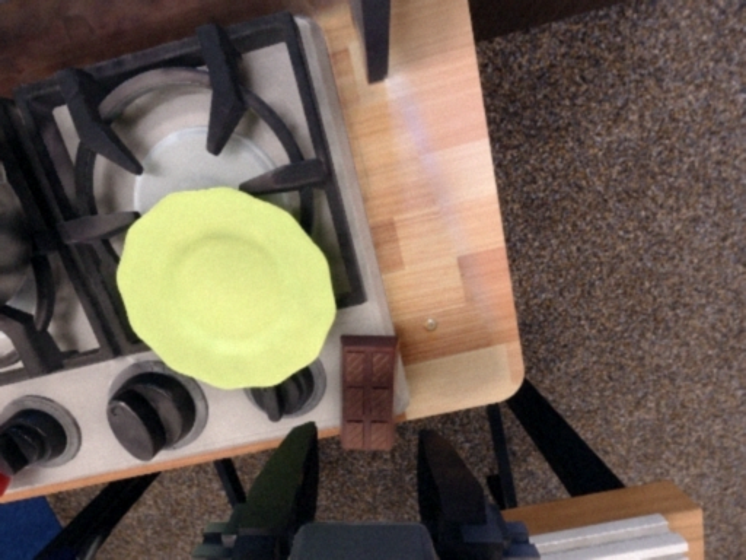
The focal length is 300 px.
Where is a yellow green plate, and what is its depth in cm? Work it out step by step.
Pixel: (264, 279)
Edges: (124, 245), (327, 332)
Span in the image = sqrt((327 - 124)**2 + (332 - 245)**2) = 221 px
Actual span ~ 9.9 cm
Distance = focal length * actual span / span in the image = 300 * 9.9 / 221 = 13.4 cm
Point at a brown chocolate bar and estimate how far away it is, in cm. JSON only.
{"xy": [363, 360], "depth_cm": 15.8}
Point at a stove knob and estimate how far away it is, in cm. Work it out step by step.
Pixel: (153, 398)
Edges: (128, 377), (172, 446)
Span in the image = sqrt((172 - 128)**2 + (446 - 377)**2) = 82 px
Actual span ~ 4.6 cm
Distance = focal length * actual span / span in the image = 300 * 4.6 / 82 = 16.8 cm
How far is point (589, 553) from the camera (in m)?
0.194
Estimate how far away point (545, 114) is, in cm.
63.6
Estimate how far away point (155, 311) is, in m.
0.142
